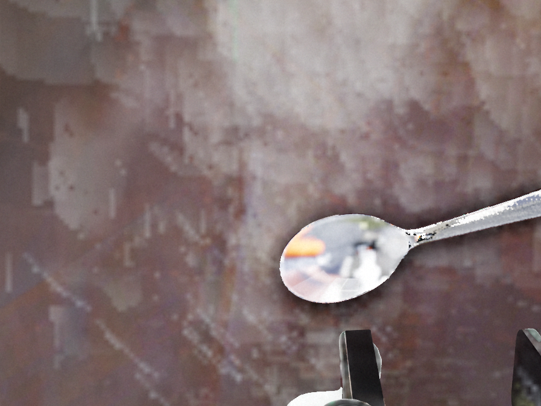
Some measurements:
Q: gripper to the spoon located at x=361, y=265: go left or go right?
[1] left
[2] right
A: [1]
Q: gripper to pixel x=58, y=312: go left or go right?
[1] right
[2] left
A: [2]
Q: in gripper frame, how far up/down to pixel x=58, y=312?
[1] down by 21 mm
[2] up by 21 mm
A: [1]
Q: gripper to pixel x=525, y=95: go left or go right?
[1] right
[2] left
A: [1]
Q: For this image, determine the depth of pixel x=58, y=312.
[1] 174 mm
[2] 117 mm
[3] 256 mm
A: [3]
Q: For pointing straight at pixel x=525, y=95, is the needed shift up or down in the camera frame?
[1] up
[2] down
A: [1]
